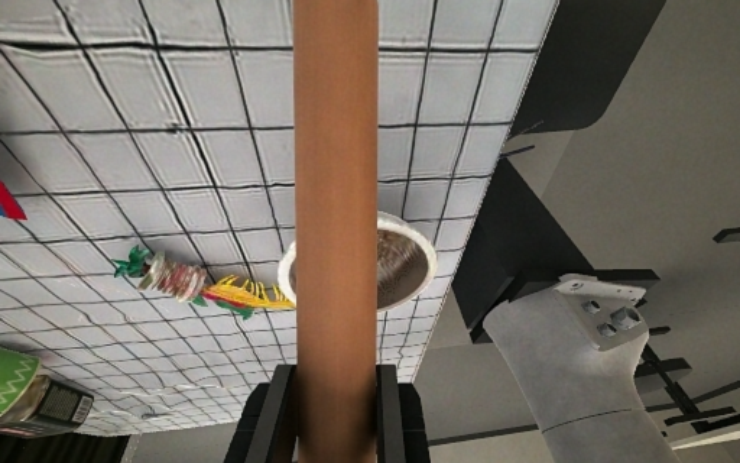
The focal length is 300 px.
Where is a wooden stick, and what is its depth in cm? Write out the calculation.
Location: (323, 358)
Endpoints: (294, 231), (377, 231)
Size in the image = 377 − 294 = 83 px
True size ≈ 2.5 cm
Distance = focal length × true size / size in the image = 300 × 2.5 / 83 = 9.0 cm
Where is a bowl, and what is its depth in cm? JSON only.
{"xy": [401, 274], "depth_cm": 29.8}
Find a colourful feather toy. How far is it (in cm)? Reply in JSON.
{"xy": [168, 277], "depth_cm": 26.4}
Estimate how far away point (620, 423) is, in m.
0.299
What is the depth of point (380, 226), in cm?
21.4
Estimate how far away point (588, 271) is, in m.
0.395
